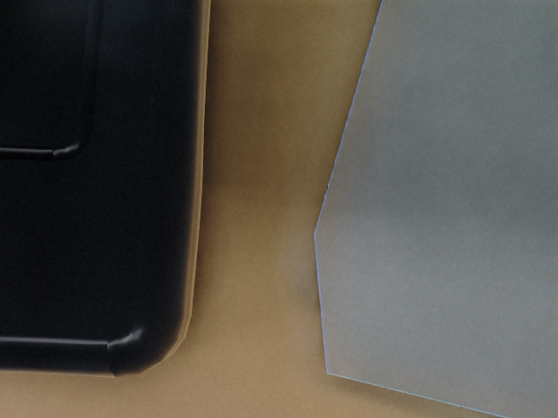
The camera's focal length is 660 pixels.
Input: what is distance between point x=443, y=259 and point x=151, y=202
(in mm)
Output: 71 millimeters
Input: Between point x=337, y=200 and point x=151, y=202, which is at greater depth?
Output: point x=337, y=200
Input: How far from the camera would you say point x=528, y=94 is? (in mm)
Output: 163 millimeters
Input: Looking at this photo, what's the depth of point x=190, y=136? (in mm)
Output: 141 millimeters
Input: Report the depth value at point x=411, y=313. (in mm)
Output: 157 millimeters
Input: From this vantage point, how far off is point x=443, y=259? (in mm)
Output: 159 millimeters
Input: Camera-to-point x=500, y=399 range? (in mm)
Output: 155 millimeters
